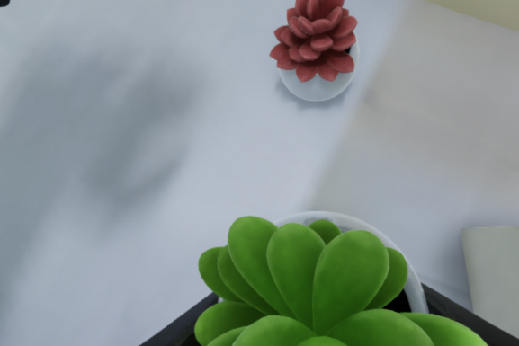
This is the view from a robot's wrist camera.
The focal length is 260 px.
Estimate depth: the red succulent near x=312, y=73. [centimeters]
17.9 cm
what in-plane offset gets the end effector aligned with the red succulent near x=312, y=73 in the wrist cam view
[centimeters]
left: 0.2 cm and up: 7.7 cm
